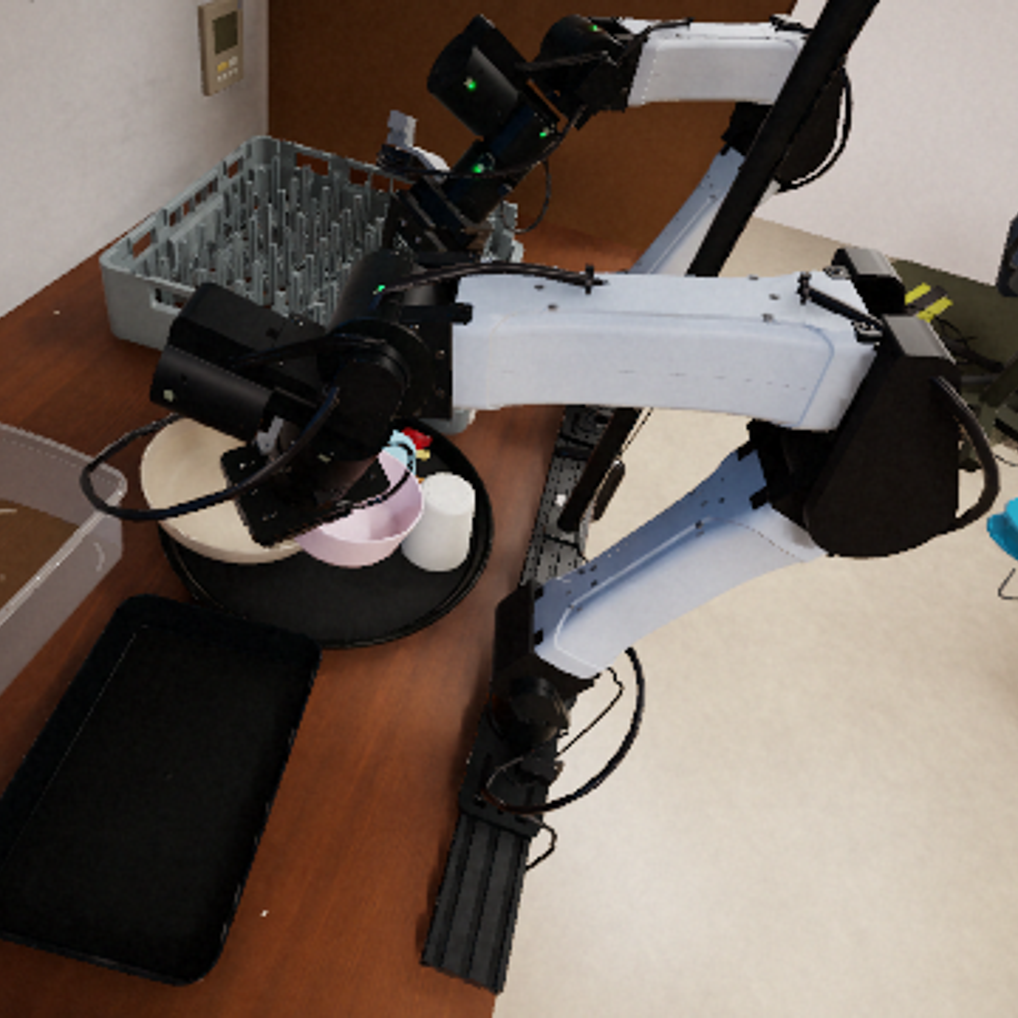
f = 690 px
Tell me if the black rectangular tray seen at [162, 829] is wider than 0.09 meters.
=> yes
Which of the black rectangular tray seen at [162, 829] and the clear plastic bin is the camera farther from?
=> clear plastic bin
